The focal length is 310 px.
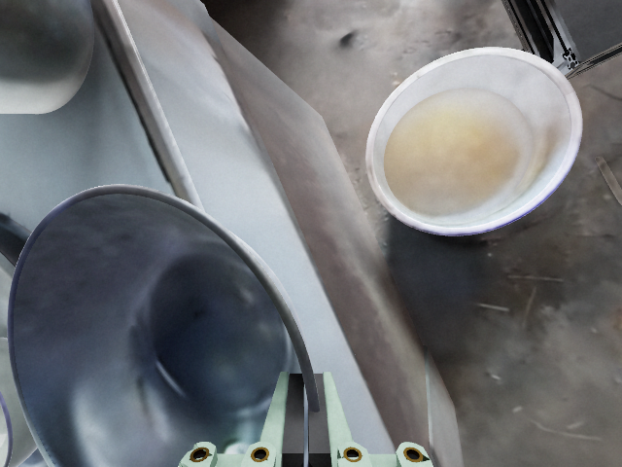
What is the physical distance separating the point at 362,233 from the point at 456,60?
0.406 meters

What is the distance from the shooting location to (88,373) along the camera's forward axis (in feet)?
0.741

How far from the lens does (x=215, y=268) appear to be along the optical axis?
0.215 metres

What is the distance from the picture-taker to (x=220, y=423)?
225 mm

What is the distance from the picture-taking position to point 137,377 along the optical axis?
0.240 meters

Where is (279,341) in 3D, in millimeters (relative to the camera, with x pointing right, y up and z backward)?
(-21, -71, -205)

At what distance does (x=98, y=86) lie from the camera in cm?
24.8

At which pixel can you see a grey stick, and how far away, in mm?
(605, 174), 736 mm

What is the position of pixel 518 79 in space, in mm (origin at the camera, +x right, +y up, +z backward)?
(358, 267, -540)

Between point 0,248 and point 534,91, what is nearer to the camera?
point 0,248

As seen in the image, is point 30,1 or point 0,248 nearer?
point 30,1

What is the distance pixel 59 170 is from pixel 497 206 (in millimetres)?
693

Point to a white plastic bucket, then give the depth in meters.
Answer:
(422, 166), 0.680 meters

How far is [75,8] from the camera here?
0.217 meters

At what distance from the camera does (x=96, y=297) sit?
226 millimetres

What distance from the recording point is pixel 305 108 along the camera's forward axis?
765 millimetres

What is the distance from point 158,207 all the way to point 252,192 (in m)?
0.143

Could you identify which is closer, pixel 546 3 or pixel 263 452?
pixel 263 452

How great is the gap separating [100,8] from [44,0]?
5.3 cm
